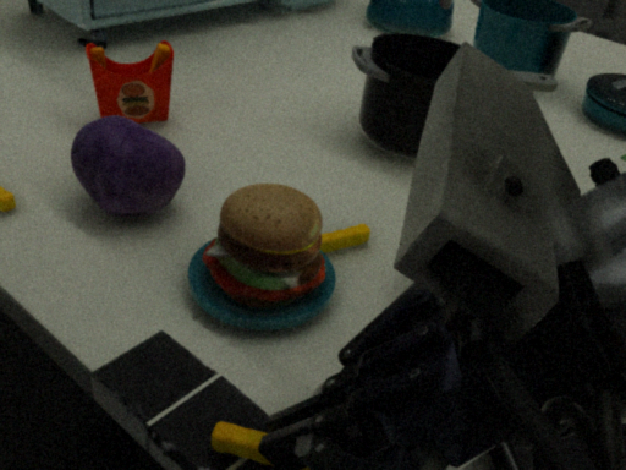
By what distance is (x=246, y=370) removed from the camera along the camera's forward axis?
0.389 m

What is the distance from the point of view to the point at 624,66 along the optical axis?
0.901m

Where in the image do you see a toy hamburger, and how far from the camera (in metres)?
(269,217), 0.396 metres

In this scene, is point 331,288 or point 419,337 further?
point 331,288

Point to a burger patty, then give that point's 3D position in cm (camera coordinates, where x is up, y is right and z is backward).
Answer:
[251,255], at (-1.2, -3.7, -40.1)

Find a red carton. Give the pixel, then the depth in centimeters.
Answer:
(121, 92), 59.7 centimeters

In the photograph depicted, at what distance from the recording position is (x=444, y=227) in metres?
0.154

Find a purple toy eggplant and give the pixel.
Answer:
(117, 158)

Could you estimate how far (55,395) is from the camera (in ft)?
4.337

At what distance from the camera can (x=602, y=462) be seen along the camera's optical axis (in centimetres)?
17.7

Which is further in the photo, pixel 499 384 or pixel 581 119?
pixel 581 119

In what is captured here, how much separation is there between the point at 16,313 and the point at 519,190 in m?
0.359

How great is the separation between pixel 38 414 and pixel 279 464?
3.658ft

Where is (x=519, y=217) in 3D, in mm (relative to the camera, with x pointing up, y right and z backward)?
(5, 53, -171)

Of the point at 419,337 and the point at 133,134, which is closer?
the point at 419,337

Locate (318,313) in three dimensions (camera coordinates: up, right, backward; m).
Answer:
(-0.051, 0.004, -0.424)

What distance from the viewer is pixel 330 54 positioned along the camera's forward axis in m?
0.826

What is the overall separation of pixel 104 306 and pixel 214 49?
465mm

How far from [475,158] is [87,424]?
1.253 m

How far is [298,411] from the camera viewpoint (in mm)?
321

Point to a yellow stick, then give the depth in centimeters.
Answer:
(340,238), 48.7 centimeters

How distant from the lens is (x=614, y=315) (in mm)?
201
